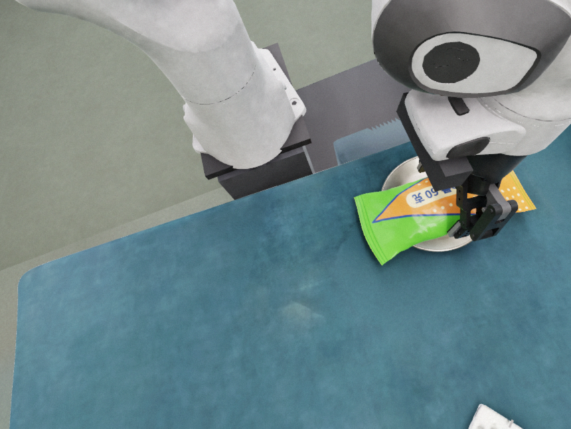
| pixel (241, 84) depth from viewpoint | 484 mm |
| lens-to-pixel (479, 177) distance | 389 mm |
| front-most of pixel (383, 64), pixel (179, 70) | Pixel (383, 64) |
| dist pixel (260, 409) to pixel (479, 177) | 364 mm |
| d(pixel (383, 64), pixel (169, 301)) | 437 mm |
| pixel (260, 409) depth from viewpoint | 490 mm |
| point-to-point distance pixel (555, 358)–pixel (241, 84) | 470 mm |
